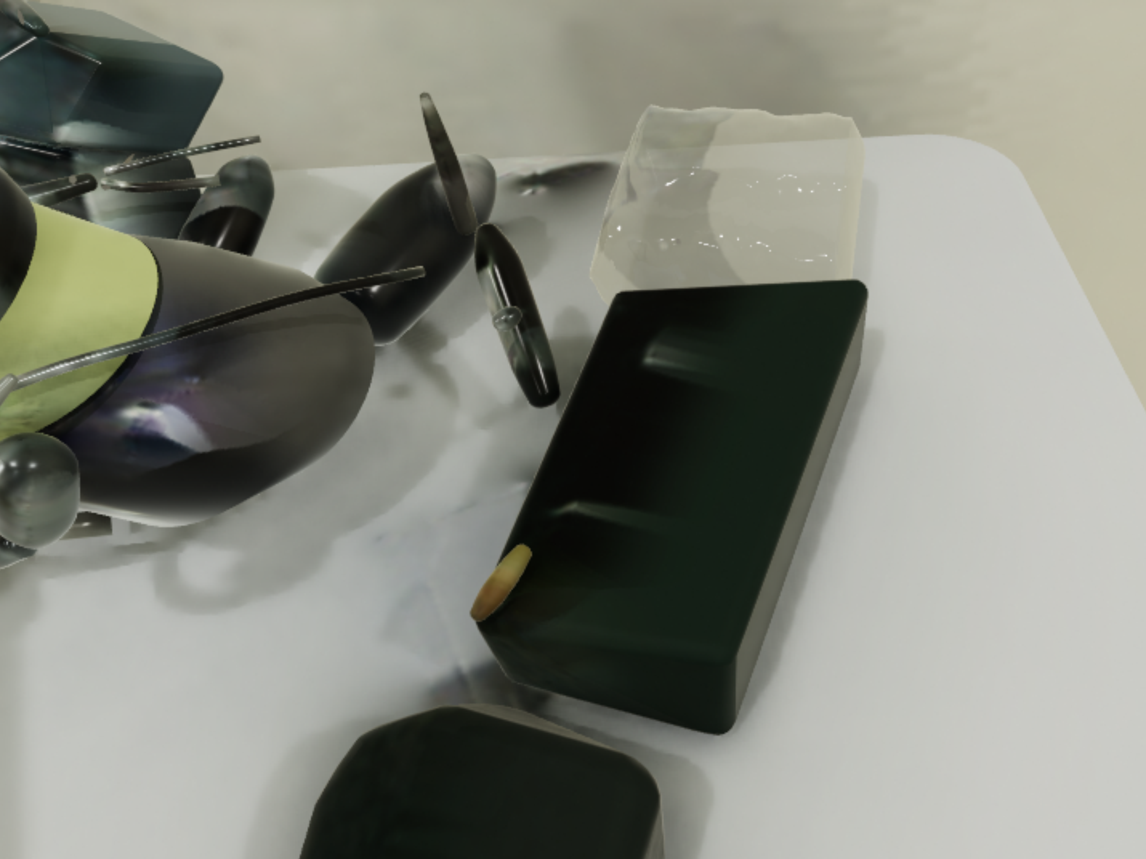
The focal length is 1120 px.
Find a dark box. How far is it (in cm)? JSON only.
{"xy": [667, 568], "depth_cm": 22.5}
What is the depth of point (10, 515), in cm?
19.0
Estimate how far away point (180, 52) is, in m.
0.29
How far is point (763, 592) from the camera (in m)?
0.23
